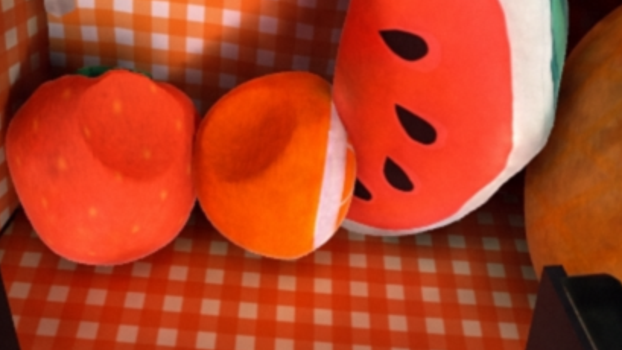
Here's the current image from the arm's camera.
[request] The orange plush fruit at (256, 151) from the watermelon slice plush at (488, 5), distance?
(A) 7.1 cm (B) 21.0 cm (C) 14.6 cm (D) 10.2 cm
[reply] A
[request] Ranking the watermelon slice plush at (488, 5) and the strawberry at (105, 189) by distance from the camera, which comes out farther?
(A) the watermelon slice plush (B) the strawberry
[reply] B
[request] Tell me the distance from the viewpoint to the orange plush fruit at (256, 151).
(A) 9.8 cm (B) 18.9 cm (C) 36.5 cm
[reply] B
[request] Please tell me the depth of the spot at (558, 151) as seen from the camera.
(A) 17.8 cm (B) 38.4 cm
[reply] A
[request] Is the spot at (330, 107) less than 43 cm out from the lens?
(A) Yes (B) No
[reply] A
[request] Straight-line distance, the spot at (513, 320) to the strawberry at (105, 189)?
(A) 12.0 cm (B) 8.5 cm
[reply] A
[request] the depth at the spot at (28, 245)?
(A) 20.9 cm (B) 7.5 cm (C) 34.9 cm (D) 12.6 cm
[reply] A
